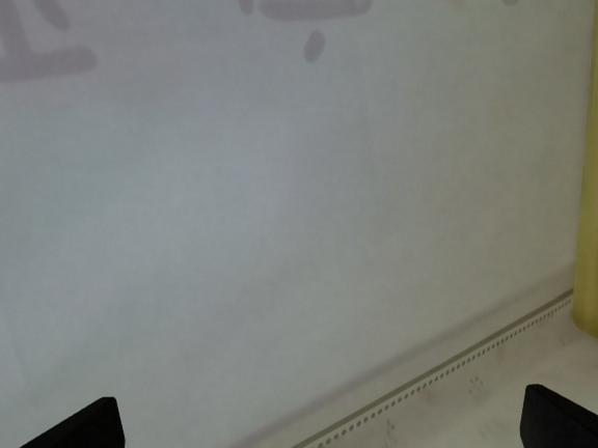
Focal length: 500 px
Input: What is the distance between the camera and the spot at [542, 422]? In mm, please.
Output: 100
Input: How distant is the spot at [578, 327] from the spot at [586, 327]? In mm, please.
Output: 12
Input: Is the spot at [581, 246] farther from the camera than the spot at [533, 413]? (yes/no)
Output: Yes
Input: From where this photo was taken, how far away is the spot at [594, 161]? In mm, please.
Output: 673
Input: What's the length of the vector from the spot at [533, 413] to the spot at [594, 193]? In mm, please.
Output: 690
